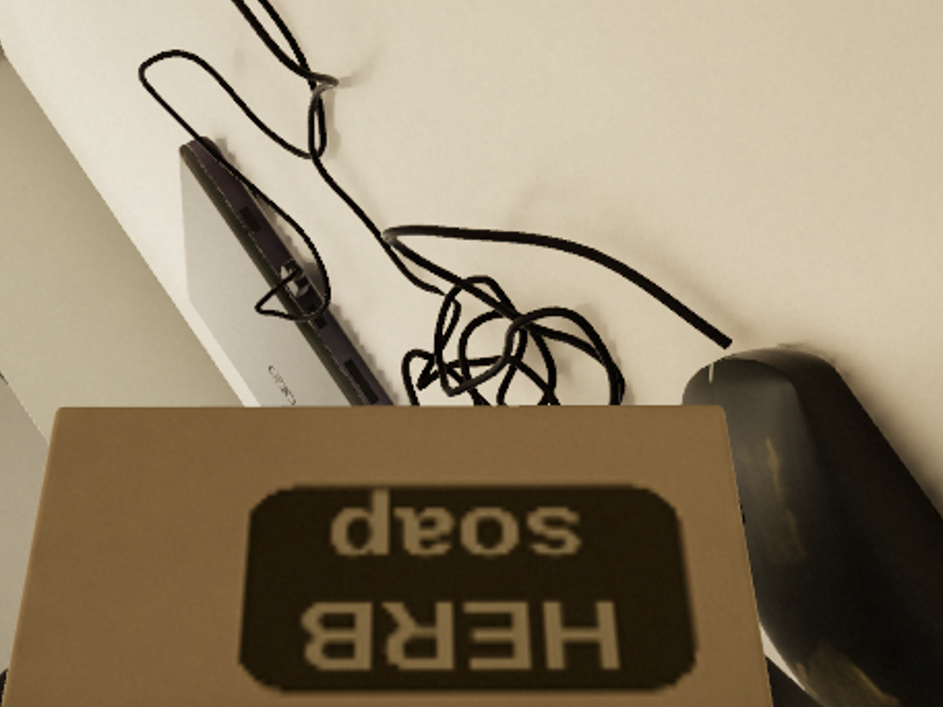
Distance from the claw tips to the black mouse cord is estimated at 150 mm.
